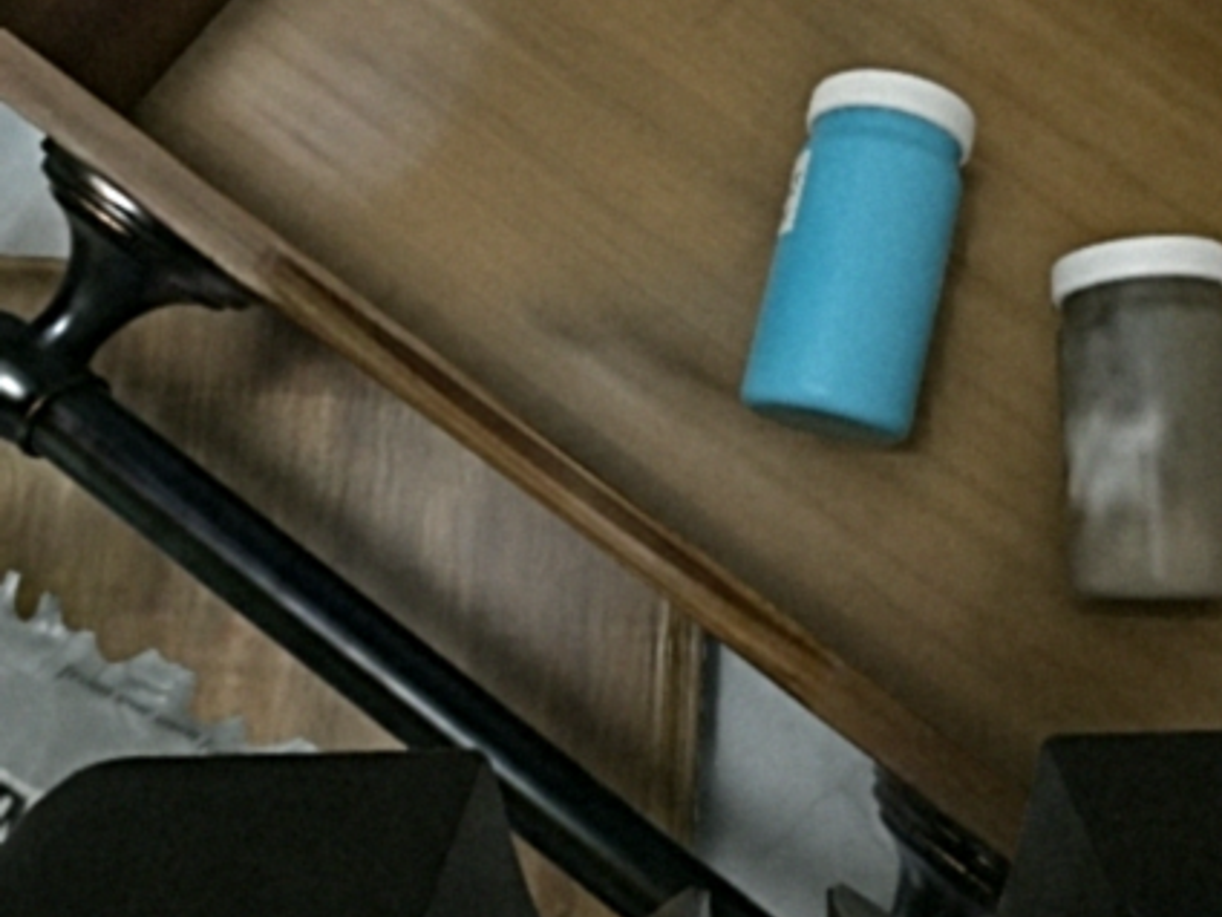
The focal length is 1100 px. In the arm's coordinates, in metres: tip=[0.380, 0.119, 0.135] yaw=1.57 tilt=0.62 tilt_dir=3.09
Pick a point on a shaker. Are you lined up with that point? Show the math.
Shaker: pixel (1154, 341)
Going straight down, the gripper lands at: (743, 744)
Gap right in the picture ≈ 0.096 m
Gap up in the picture ≈ 0.097 m
Picture right, in the arm's axes = (cos(yaw), sin(yaw)) = (cos(1.57), sin(1.57)) = (0.001, 1.000)
Picture up, in the arm's axes = (-sin(yaw), cos(yaw)) = (-1.000, 0.001)
Move = gap right * picture right + gap up * picture up = 0.096 * (0.001, 1.000) + 0.097 * (-1.000, 0.001) = (-0.097, 0.096) m
Goal = tip + move = (0.380, 0.119) + (-0.097, 0.096) = (0.283, 0.215) m
Length of the move = sqrt((-0.097)^2 + 0.096^2) = 0.136 m
Lined up (within 0.02 m)? 0.136 >= 0.02, so no
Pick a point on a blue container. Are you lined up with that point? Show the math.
Blue container: pixel (860, 370)
Going straight down, the gripper lands at: (743, 744)
Gap right in the picture ≈ 0.028 m
Gap up in the picture ≈ 0.092 m
Picture right, in the arm's axes = (cos(yaw), sin(yaw)) = (cos(1.57), sin(1.57)) = (0.001, 1.000)
Picture up, in the arm's axes = (-sin(yaw), cos(yaw)) = (-1.000, 0.001)
Move = gap right * picture right + gap up * picture up = 0.028 * (0.001, 1.000) + 0.092 * (-1.000, 0.001) = (-0.092, 0.028) m
Goal = tip + move = (0.380, 0.119) + (-0.092, 0.028) = (0.288, 0.147) m
Length of the move = sqrt((-0.092)^2 + 0.028^2) = 0.096 m
Lined up (within 0.02 m)? 0.096 >= 0.02, so no
